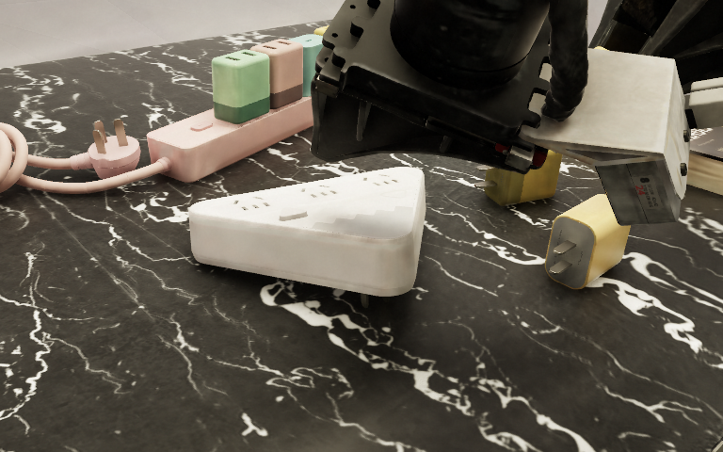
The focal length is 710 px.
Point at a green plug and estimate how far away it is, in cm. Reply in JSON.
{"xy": [251, 99], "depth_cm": 52.5}
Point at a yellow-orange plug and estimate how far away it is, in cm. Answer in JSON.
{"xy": [587, 246], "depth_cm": 38.6}
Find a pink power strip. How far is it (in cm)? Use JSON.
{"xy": [173, 144], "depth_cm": 48.8}
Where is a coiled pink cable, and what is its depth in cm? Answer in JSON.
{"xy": [118, 148], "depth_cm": 49.5}
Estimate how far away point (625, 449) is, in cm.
29.6
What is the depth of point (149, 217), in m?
0.454
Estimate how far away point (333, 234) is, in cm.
35.1
